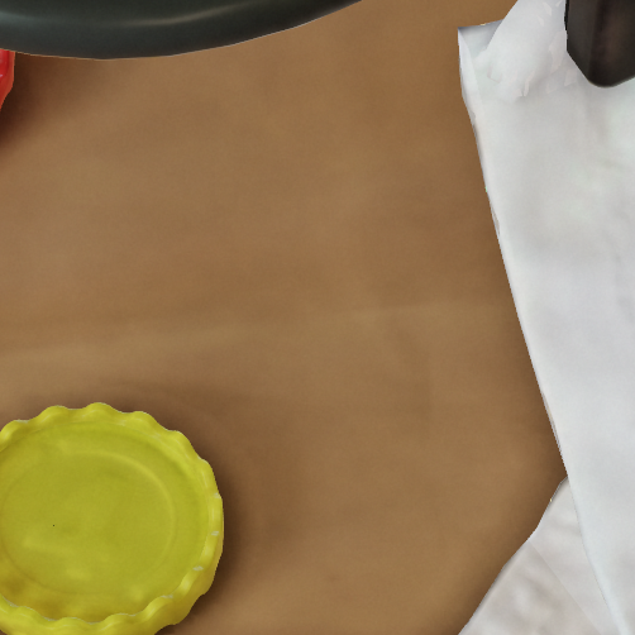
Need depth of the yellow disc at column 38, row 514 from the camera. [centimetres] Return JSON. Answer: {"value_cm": 52.5}
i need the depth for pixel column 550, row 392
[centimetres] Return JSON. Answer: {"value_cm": 51.9}
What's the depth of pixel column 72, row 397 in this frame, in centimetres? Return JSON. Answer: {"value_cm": 54.0}
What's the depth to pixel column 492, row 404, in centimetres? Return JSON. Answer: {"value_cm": 54.1}
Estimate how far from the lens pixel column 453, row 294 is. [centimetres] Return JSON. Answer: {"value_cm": 55.0}
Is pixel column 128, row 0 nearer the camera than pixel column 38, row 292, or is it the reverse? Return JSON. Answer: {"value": "pixel column 128, row 0"}
